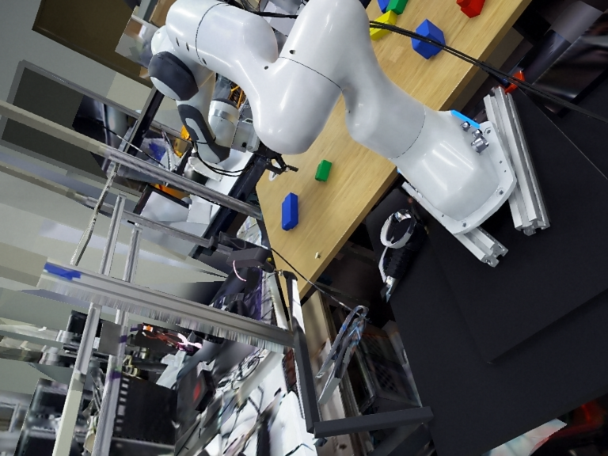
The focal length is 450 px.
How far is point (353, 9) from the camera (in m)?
0.647
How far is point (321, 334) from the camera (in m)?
1.642
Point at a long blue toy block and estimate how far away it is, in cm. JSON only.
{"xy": [292, 218], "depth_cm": 152.3}
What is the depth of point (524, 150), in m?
0.790
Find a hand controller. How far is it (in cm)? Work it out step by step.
Position in the image: (407, 238)
Edges: (380, 232), (412, 251)
Size in the image = sqrt((412 - 380)^2 + (251 - 232)^2) = 37 px
True size: about 8.2 cm
Depth = focal length * true size / size in the image = 450 * 8.2 / 37 = 99.7 cm
